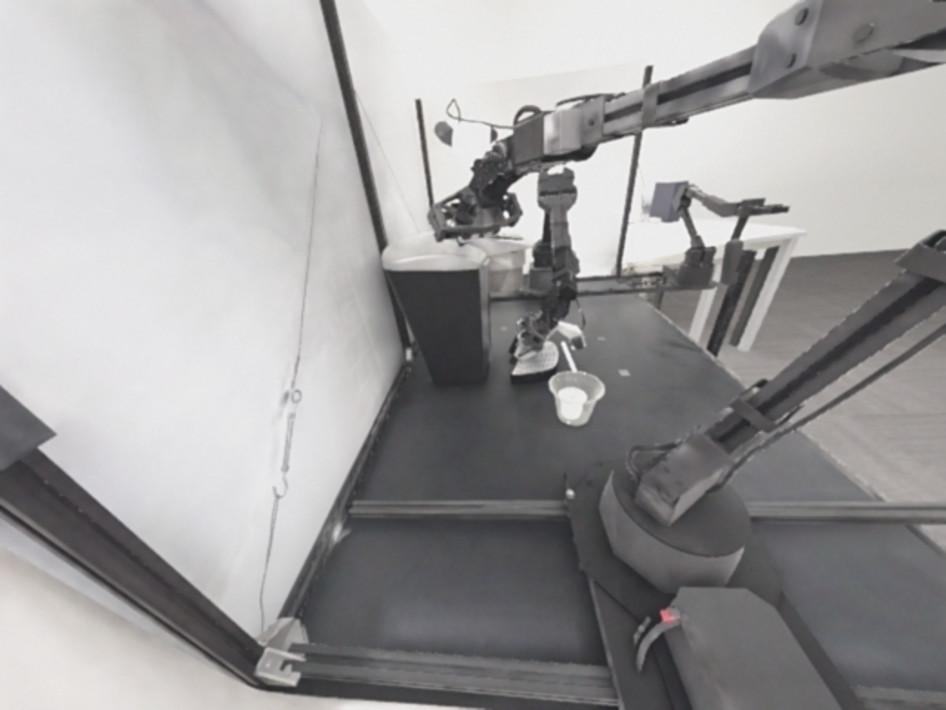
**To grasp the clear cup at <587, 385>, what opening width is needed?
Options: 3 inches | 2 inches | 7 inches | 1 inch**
3 inches

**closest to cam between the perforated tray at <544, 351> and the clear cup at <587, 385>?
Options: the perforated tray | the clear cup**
the clear cup

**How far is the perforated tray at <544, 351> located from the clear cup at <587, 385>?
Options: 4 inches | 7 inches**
7 inches

